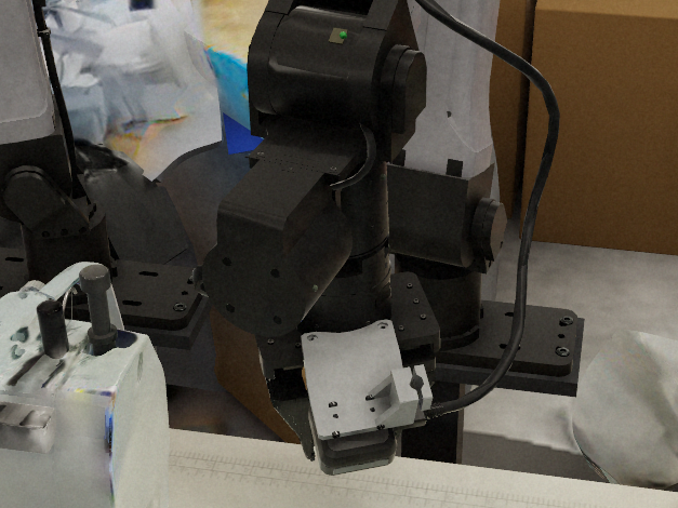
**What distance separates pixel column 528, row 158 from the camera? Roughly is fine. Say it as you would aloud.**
two hundred forty-eight centimetres

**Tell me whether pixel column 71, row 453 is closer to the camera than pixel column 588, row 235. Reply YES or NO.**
YES

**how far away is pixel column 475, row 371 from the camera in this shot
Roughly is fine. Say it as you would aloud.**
ninety-eight centimetres

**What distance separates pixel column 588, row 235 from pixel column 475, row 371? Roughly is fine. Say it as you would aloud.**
one hundred sixty-one centimetres

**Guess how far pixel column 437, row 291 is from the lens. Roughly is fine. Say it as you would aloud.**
ninety-six centimetres

